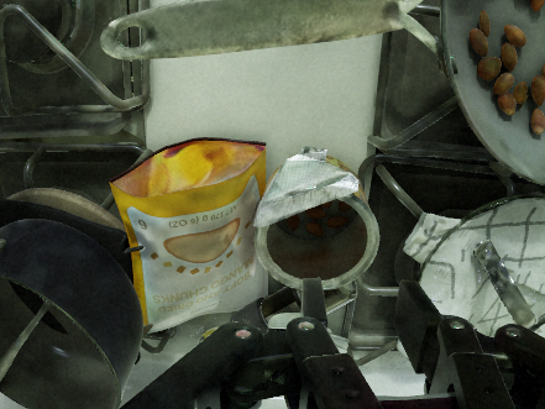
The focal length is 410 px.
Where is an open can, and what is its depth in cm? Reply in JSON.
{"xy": [294, 256], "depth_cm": 32.6}
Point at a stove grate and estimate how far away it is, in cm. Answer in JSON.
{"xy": [434, 152], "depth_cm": 29.8}
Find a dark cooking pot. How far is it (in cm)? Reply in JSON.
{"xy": [104, 326], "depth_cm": 24.9}
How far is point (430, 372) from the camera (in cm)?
12.1
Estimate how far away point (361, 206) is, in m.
0.263
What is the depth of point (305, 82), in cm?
28.6
